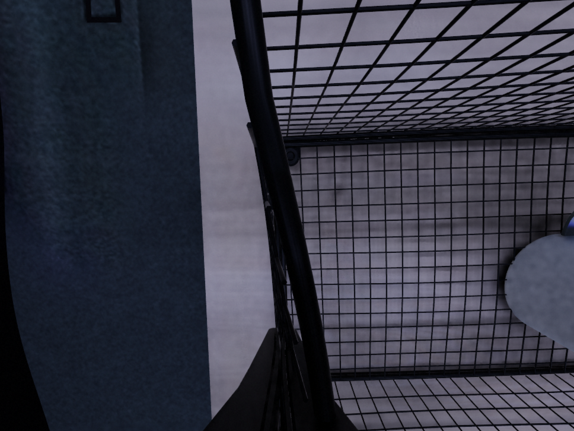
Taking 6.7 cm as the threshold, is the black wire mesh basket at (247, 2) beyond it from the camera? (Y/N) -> N
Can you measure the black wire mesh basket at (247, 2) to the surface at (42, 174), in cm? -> 108.8
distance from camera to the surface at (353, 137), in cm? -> 19.0
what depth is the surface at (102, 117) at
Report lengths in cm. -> 76.4
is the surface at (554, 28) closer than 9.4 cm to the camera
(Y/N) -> N
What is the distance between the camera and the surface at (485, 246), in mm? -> 210
